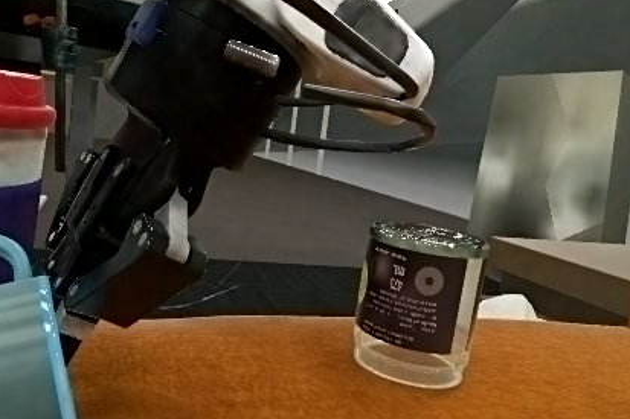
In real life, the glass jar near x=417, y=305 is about 12.3 centimeters long.
